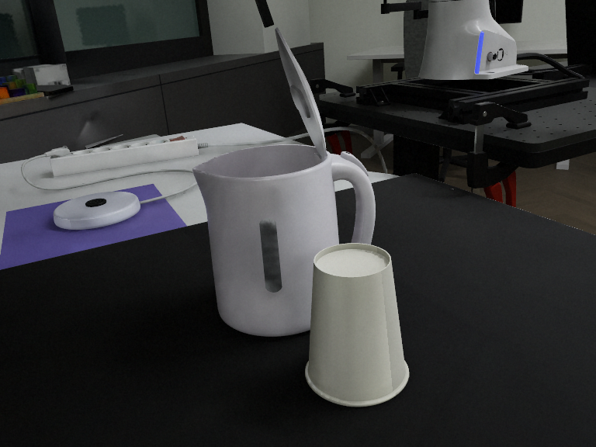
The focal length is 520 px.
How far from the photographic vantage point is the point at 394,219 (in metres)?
0.75

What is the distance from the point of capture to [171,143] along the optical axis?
120.4 centimetres

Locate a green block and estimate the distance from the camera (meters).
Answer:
(29, 88), 2.064 meters

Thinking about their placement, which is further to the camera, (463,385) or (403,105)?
(403,105)

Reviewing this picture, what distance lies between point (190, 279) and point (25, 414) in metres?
0.24

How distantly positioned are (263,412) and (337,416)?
0.06 metres

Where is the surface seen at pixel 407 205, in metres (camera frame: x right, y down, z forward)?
(0.169, -0.028, 0.799)

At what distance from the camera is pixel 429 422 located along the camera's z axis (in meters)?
0.38

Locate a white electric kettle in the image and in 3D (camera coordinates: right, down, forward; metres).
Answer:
[285,208], at (-0.010, -0.013, 0.449)

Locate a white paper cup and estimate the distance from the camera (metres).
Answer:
(366, 376), 0.395 metres

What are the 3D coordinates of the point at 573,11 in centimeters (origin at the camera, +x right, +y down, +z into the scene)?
(72.9, -56.1, 137.5)

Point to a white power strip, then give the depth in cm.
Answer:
(173, 147), 120.8 cm

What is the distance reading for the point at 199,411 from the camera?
408 millimetres

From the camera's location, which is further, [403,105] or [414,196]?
[403,105]

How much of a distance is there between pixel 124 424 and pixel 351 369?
18.0cm

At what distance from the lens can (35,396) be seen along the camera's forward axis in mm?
438

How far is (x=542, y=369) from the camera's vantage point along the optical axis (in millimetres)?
427

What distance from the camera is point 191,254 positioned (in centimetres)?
68.6

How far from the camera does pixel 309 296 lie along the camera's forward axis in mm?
484

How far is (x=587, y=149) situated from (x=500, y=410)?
0.57m
